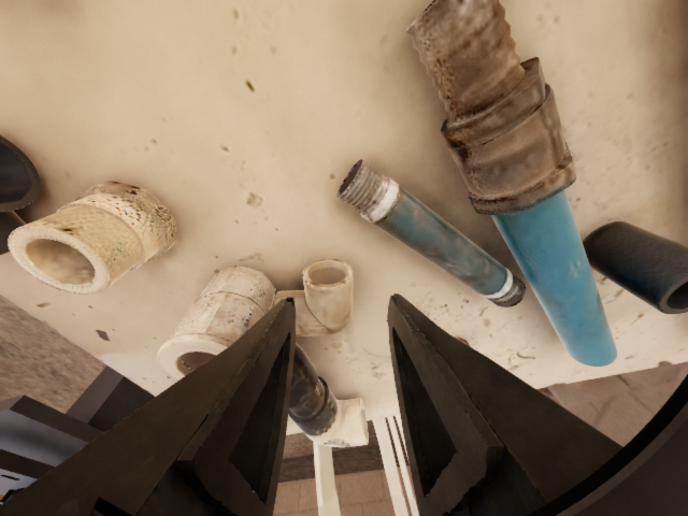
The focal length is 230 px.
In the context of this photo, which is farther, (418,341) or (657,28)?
(657,28)

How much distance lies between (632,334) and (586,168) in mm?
174

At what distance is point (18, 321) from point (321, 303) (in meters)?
1.802

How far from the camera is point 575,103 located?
10.0 centimetres

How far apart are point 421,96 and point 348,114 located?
3.1 cm

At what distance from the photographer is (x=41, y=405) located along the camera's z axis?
21.9 centimetres

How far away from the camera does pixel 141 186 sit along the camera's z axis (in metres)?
0.111

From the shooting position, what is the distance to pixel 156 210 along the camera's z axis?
0.112 metres

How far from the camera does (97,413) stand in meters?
0.273

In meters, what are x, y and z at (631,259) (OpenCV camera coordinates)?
(0.143, 0.001, 0.115)

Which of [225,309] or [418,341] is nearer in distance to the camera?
[418,341]

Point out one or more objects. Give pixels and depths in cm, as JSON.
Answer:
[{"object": "cream pipe fitting", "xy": [101, 235], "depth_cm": 8.9}, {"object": "short threaded pipe", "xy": [371, 187], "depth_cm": 9.6}, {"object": "beige pipe fitting", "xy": [257, 291], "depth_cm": 12.9}, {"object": "blue pipe", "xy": [518, 133], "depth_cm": 7.3}, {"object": "cream elbow fitting", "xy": [333, 299], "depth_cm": 11.9}]

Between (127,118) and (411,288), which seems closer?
(127,118)

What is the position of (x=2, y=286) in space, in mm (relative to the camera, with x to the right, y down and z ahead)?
(-205, 17, 140)

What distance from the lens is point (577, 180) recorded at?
11.8cm

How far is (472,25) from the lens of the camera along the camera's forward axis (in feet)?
0.204

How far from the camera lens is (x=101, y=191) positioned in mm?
104

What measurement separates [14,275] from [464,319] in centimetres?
28.7
